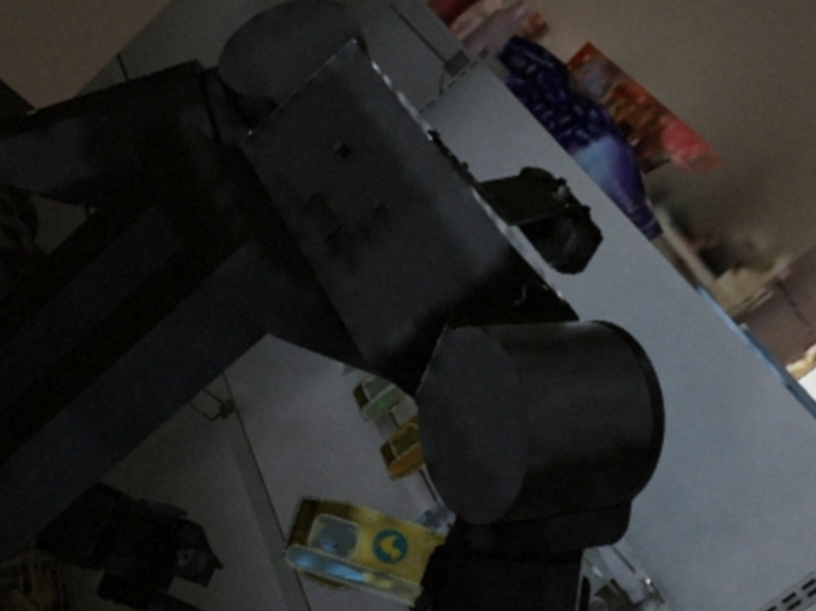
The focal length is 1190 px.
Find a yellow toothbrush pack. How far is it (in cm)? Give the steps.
Pixel: (325, 545)
Edge pixels: (349, 589), (374, 510)
Size in the image = sqrt((374 - 349)^2 + (589 - 510)^2) = 83 px
Real size: about 8.4 cm
Distance = focal length * real size / size in the image = 1190 * 8.4 / 83 = 120.4 cm
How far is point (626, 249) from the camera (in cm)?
165.6
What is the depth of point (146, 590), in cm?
108.9
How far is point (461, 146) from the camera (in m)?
2.013
